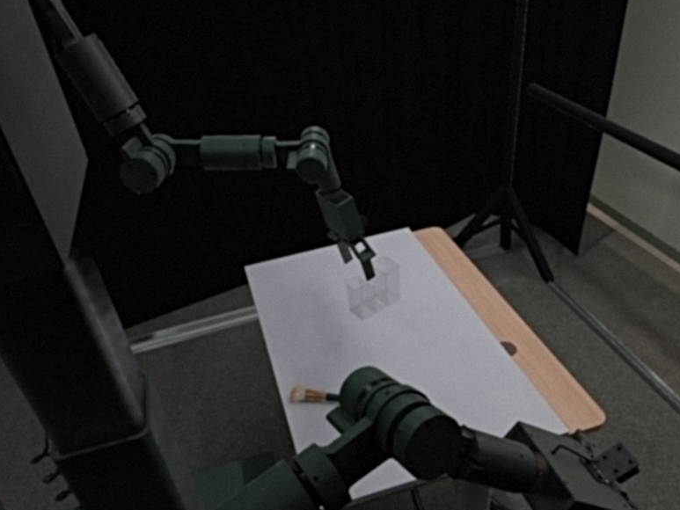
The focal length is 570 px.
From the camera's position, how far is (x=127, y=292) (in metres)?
2.344

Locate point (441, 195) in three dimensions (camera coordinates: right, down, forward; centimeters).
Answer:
(48.1, -28.1, 271.9)

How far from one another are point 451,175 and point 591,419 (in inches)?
69.08

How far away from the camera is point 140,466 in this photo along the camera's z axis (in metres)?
0.861

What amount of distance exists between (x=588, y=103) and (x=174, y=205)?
1.664 meters

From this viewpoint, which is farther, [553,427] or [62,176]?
[553,427]

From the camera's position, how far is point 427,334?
51.70 inches

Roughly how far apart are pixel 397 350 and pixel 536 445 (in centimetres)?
76.5

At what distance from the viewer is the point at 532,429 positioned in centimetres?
54.4

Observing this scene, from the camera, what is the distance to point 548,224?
2.694m

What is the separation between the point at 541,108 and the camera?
8.009ft

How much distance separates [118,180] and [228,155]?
123.2cm

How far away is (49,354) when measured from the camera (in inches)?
28.51

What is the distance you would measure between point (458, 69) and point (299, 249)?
41.52 inches

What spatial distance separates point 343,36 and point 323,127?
14.26 inches

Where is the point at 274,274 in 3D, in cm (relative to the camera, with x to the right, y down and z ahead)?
(-18.1, 5.6, 157.0)

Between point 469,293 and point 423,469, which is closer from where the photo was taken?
point 423,469

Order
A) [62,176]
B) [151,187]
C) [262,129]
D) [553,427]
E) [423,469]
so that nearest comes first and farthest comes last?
[423,469] → [62,176] → [151,187] → [553,427] → [262,129]

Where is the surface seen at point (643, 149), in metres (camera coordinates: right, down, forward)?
(0.829, -0.286, 1.575)

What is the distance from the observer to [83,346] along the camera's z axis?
0.732m

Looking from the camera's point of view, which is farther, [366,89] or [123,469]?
[366,89]

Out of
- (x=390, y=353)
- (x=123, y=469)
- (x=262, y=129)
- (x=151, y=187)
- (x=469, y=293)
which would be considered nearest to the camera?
(x=123, y=469)

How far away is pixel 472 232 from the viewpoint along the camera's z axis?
251.3 centimetres
